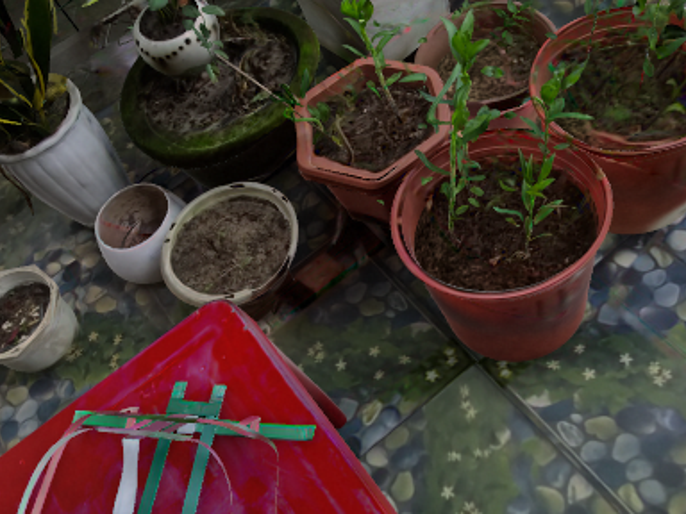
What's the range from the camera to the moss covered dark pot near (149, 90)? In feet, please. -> Close to 5.0 ft.
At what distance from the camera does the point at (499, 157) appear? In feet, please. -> Its depth is about 4.1 ft.
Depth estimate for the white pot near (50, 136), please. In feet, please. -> Approximately 4.6 ft.
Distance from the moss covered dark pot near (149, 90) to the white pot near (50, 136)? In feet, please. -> 0.7 ft or so.
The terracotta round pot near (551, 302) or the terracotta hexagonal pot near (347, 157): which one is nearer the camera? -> Closer: the terracotta round pot
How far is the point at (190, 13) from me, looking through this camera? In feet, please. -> 4.2 ft, roughly.
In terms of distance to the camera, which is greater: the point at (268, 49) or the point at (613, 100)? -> Looks like the point at (268, 49).
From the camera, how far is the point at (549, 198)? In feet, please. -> Estimated at 3.9 ft.
